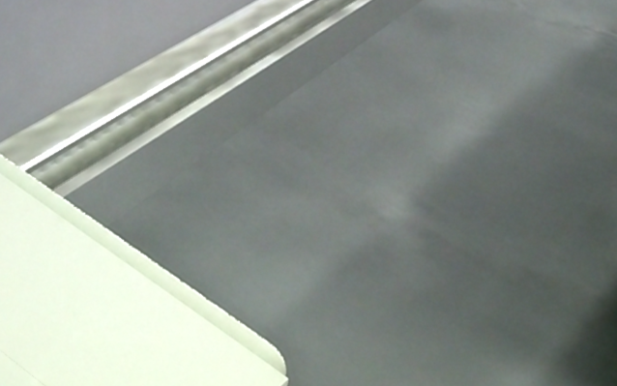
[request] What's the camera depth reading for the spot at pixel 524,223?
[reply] 189 mm
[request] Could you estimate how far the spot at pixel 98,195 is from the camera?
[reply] 182 mm
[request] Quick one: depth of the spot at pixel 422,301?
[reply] 170 mm
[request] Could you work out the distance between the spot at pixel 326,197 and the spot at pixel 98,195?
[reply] 42 mm
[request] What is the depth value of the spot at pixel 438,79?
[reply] 220 mm
